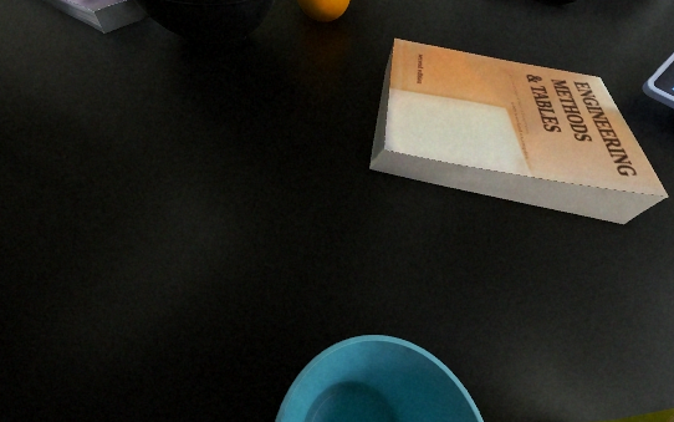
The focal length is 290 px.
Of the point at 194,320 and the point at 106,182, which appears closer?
the point at 194,320

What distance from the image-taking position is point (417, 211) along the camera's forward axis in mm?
261

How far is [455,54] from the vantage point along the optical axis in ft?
1.162

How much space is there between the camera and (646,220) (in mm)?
284

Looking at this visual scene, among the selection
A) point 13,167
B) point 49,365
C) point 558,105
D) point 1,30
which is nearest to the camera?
point 49,365

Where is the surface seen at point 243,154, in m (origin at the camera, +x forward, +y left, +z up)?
(0.277, 0.087, 0.050)

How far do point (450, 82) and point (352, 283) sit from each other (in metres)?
0.243

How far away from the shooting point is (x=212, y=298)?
7.74 inches

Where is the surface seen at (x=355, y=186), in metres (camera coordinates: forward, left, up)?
(0.270, -0.017, 0.021)

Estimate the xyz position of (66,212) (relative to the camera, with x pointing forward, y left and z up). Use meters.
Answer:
(0.222, 0.207, -0.003)

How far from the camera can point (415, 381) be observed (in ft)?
0.425

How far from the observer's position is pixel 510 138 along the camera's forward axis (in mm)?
281

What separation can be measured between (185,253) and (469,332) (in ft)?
0.699

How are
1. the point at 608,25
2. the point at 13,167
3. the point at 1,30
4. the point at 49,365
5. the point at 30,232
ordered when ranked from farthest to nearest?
the point at 608,25 → the point at 1,30 → the point at 13,167 → the point at 30,232 → the point at 49,365

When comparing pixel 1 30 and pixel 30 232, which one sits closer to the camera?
pixel 30 232

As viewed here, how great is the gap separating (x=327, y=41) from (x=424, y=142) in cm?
24.1

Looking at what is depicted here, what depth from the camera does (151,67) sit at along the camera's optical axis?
33.8 centimetres

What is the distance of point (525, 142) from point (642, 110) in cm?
26.9

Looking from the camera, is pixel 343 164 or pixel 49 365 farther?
pixel 343 164

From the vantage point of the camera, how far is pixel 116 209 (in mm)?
228

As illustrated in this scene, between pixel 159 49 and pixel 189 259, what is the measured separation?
291 millimetres

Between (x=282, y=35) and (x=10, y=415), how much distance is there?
1.458 ft

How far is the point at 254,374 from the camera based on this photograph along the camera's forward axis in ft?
0.566
